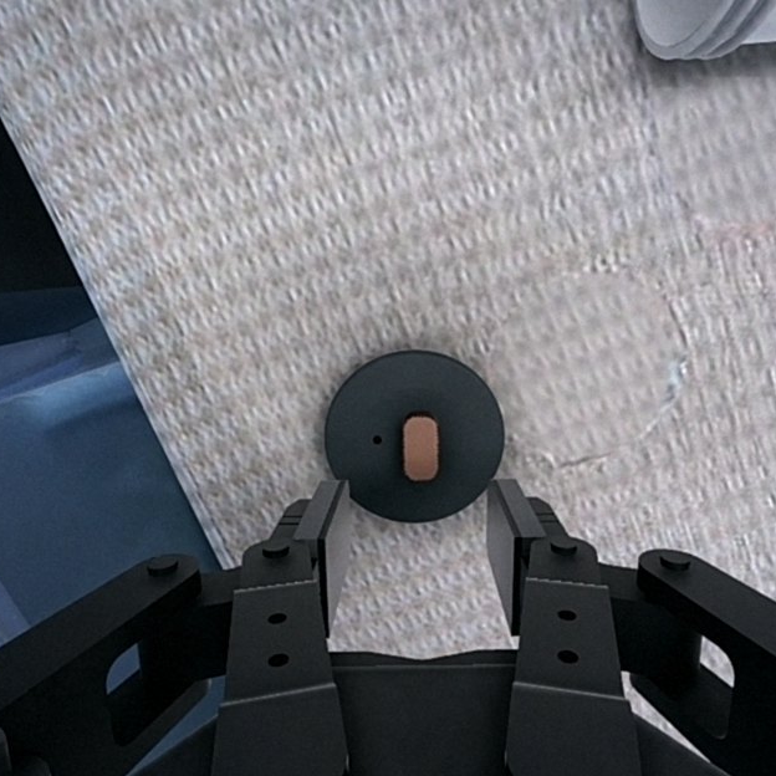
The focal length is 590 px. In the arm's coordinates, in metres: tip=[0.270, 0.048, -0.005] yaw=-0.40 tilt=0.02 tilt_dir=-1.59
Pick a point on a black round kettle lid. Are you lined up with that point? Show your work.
Black round kettle lid: pixel (386, 432)
Going straight down, the gripper lands at: (416, 464)
Error right in the picture ≈ -0.010 m
Error up in the picture ≈ 0.010 m
Picture right, in the arm's axes = (cos(yaw), sin(yaw)) = (cos(-0.40), sin(-0.40)) = (0.921, -0.389)
Picture up, in the arm's axes = (-sin(yaw), cos(yaw)) = (0.389, 0.921)
Move = error right · picture right + error up · picture up = -0.010 · (0.921, -0.389) + 0.010 · (0.389, 0.921) = (-0.005, 0.013) m
Goal = tip + move = (0.270, 0.048) + (-0.005, 0.013) = (0.265, 0.061) m
Length of the move = √((-0.005)² + 0.013²) = 0.014 m
Lined up (within 0.02 m)? 0.014 < 0.02, so yes
